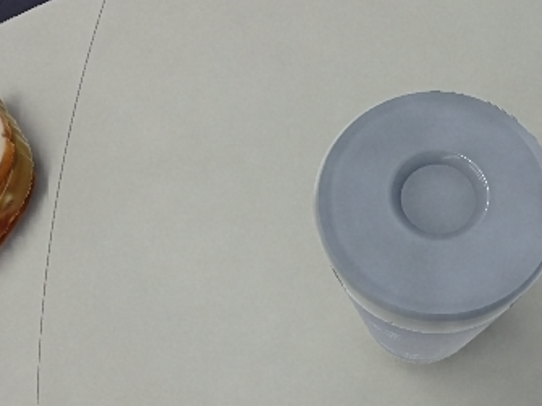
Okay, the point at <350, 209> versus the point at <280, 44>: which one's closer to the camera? the point at <350, 209>
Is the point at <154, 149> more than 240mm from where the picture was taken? yes
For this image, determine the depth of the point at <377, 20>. 322mm
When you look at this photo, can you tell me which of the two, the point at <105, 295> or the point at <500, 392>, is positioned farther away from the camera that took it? the point at <105, 295>
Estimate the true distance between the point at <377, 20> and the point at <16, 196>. 296mm
